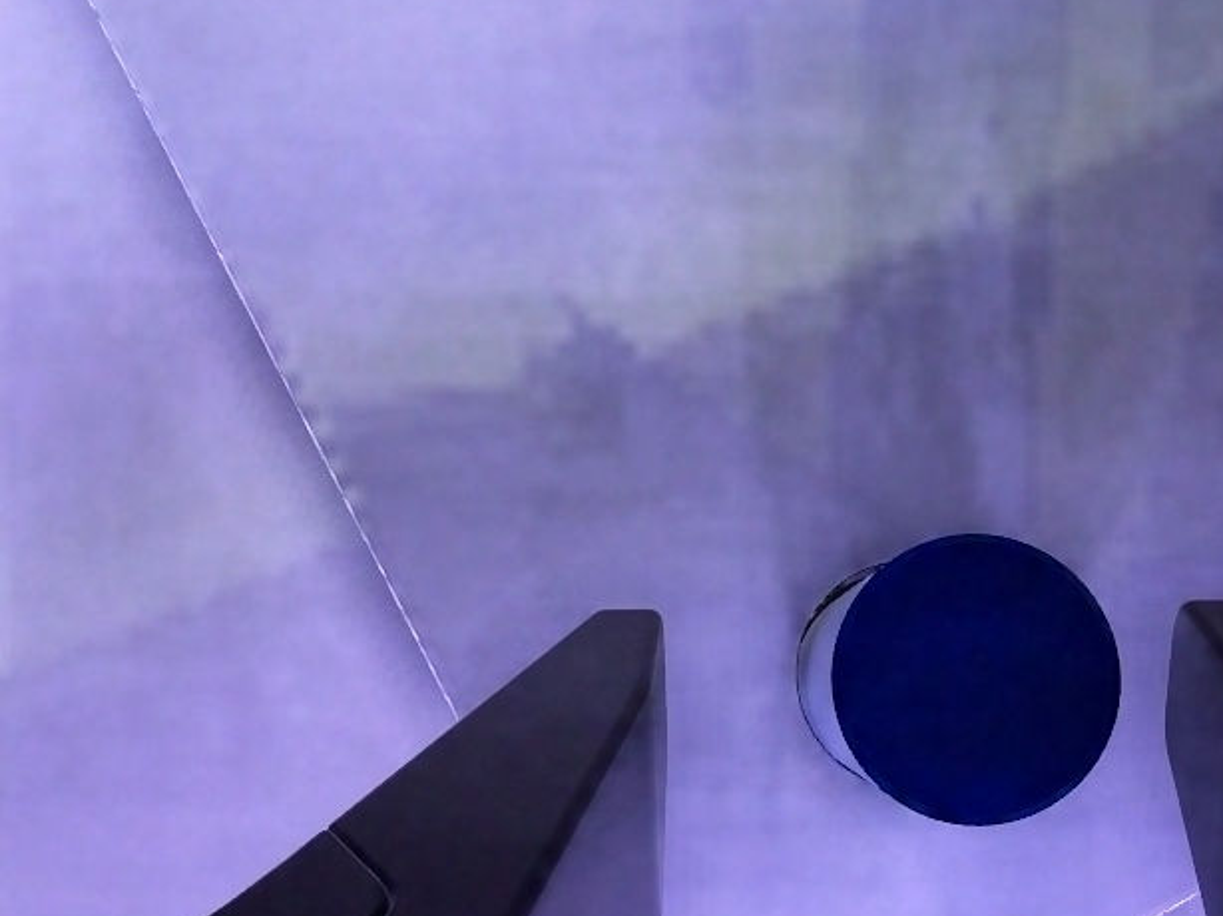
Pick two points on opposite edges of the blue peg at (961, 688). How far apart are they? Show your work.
Real size ≈ 1.7 cm
Endpoints: (850, 769), (1093, 595)
Apparent size = sqrt((1093 - 850)^2 + (769 - 595)^2) = 299 px
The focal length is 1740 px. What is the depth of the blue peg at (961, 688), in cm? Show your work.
Distance from the camera = focal length * real size / apparent size = 1740 * 1.7 / 299 = 9.9 cm
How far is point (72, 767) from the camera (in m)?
0.14
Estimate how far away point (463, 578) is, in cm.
13.0
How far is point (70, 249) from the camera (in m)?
0.15
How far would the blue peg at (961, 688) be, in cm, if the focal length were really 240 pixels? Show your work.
Distance from the camera = focal length * real size / apparent size = 240 * 1.7 / 299 = 1.4 cm
